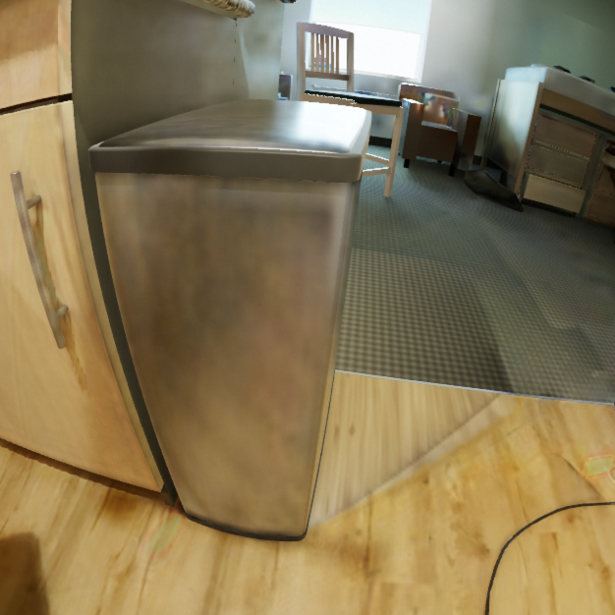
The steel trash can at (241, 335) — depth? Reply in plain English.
From the look of it, the steel trash can at (241, 335) is 14.3 inches from the camera.
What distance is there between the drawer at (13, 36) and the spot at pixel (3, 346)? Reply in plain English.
The drawer at (13, 36) and the spot at pixel (3, 346) are 16.0 inches apart.
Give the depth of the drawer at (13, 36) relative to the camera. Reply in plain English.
The estimated depth of the drawer at (13, 36) from the camera is 8.9 inches.
